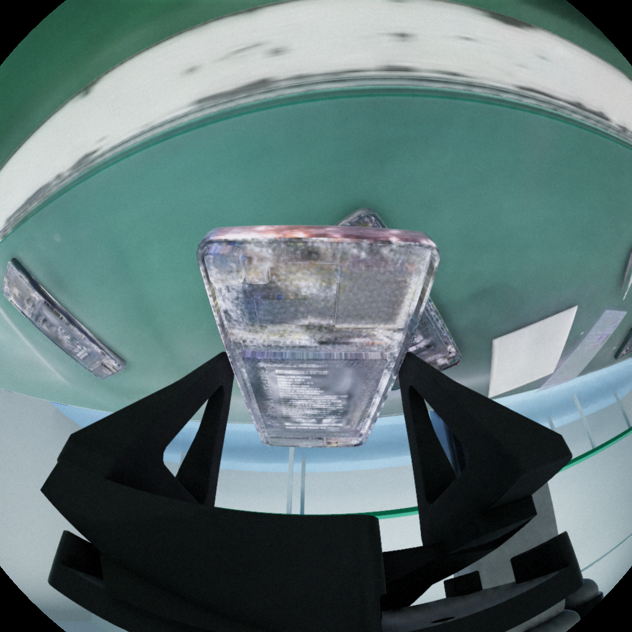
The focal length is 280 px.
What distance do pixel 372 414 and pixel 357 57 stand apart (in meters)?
0.182

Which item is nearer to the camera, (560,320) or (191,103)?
(191,103)

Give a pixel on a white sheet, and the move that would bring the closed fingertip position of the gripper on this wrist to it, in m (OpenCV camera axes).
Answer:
(510, 352), offset (0.184, 0.014, 0.101)

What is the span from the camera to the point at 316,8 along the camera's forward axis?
0.204 feet

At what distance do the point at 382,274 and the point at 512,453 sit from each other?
0.060 m

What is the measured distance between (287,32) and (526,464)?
0.158 meters

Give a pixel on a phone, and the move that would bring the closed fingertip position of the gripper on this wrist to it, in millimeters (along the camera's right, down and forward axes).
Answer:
(299, 364), offset (-7, -1, -5)

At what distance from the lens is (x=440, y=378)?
8.4 centimetres

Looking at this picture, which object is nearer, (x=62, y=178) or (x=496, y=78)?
(x=496, y=78)

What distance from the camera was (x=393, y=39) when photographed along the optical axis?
0.232 feet

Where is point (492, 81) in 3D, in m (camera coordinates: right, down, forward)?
(0.081, -0.108, 0.076)

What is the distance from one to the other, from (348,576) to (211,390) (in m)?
0.079

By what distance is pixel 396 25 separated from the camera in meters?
0.066

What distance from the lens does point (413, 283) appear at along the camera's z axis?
0.084 m

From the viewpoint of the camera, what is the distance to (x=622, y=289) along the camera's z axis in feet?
0.501

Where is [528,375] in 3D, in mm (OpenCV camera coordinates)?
(245, 69, 251)

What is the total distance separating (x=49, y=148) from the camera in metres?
0.088

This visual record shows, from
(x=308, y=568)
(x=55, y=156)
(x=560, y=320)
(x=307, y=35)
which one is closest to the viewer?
(x=308, y=568)

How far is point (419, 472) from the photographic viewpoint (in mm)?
88
